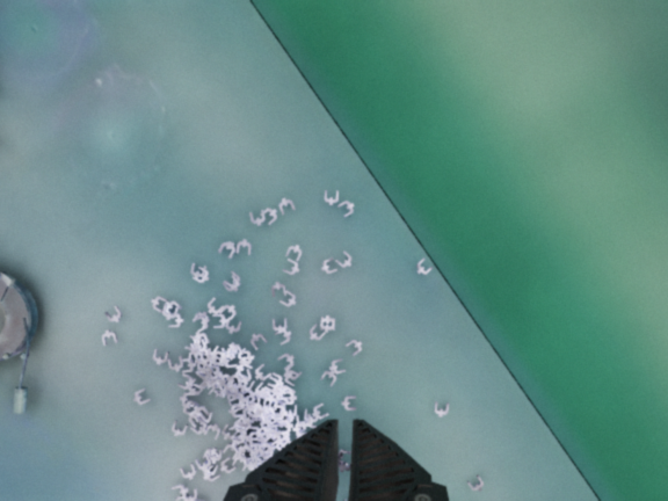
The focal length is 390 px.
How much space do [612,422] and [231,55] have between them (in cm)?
25.7

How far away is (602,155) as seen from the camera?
0.588 ft

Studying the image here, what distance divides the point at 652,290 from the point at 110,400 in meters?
0.269

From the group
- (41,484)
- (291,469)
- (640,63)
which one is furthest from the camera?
(41,484)

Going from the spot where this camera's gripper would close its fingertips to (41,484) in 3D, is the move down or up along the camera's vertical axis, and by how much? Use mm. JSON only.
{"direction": "down", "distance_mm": 32}

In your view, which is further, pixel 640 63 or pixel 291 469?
pixel 640 63

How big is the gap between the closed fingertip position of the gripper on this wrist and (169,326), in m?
0.101

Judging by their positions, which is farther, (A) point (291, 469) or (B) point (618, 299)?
(B) point (618, 299)

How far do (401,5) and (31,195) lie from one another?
19.8 cm

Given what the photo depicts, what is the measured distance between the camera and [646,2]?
0.175 m

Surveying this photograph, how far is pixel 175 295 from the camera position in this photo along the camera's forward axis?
0.197 m

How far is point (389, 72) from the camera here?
0.611 ft

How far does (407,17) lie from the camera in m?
0.185

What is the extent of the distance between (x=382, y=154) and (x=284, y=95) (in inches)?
2.11

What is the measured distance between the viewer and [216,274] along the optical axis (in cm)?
19.5

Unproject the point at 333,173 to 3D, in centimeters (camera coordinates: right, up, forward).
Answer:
(0.0, 3.7, 18.9)

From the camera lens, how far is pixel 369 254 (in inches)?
7.42

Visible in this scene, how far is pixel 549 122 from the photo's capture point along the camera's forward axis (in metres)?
0.181

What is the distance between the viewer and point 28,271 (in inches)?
7.99

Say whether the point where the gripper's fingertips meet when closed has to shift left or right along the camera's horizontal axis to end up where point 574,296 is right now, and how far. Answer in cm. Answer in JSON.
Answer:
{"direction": "right", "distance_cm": 11.3}

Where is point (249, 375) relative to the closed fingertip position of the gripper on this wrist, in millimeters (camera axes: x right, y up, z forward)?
(-45, 23, 33)

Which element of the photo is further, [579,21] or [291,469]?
[579,21]

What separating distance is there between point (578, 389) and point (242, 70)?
0.224 metres

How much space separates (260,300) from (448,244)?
0.311 feet

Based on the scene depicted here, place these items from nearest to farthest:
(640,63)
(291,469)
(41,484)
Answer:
(291,469) → (640,63) → (41,484)

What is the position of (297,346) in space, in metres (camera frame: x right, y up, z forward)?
(-0.017, -0.046, 0.193)

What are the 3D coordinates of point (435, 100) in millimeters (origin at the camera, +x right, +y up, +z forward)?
(49, 72, 185)
